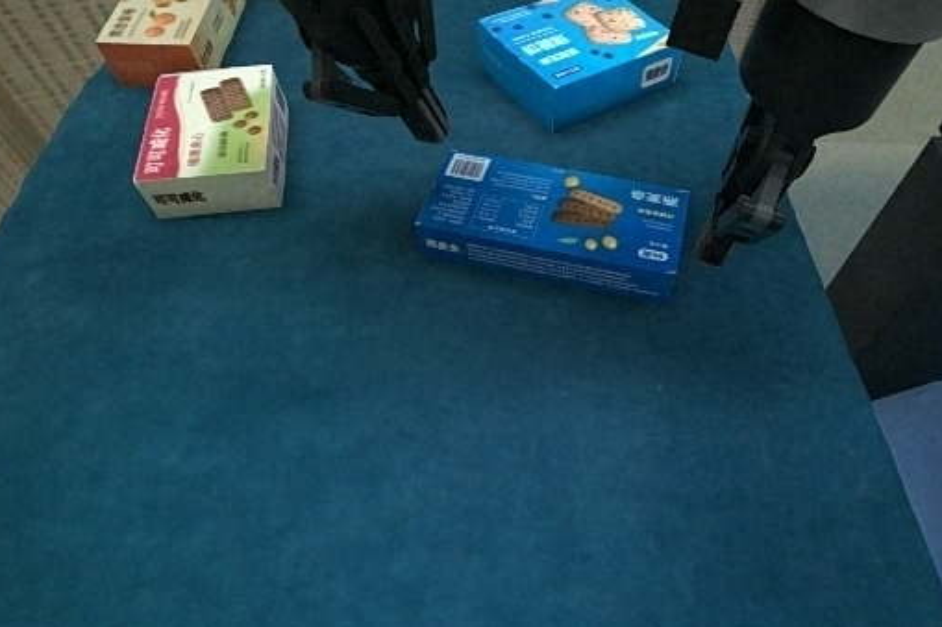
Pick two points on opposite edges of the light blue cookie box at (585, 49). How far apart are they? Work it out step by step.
Real span ≈ 18.0 cm
Endpoints: (498, 84), (656, 21)
Span in the image = √((656 - 498)² + (84 - 21)²) = 170 px
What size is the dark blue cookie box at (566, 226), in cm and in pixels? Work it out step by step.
Real span ≈ 21.1 cm
Endpoints: (425, 200), (680, 248)
Span in the image = √((680 - 425)² + (248 - 200)²) = 259 px
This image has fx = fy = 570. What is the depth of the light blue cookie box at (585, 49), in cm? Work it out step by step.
Depth = focal length · real span / span in the image = 570 · 18.0 / 170 = 60.4 cm
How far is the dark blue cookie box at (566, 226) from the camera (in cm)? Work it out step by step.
Depth = focal length · real span / span in the image = 570 · 21.1 / 259 = 46.4 cm
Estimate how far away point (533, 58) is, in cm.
55.7
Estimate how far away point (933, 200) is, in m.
0.590
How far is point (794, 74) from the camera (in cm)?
26.4
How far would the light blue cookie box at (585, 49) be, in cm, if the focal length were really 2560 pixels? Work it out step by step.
Depth = focal length · real span / span in the image = 2560 · 18.0 / 170 = 271.1 cm
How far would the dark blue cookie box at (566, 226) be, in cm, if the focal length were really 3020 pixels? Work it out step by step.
Depth = focal length · real span / span in the image = 3020 · 21.1 / 259 = 246.0 cm
